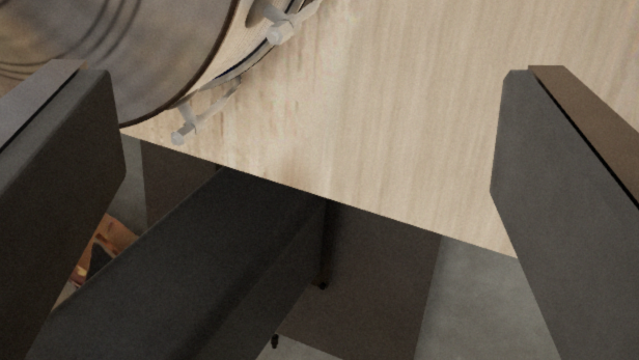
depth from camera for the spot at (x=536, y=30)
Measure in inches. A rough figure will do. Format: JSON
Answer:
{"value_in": 12}
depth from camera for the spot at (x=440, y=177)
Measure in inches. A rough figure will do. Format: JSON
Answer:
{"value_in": 15}
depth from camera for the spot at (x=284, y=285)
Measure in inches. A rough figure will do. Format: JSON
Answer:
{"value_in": 31}
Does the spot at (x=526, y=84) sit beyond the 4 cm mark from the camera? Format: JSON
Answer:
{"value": true}
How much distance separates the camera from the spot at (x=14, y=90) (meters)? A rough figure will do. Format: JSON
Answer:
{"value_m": 0.06}
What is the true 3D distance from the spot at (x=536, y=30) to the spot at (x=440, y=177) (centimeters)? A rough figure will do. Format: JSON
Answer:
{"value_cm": 10}
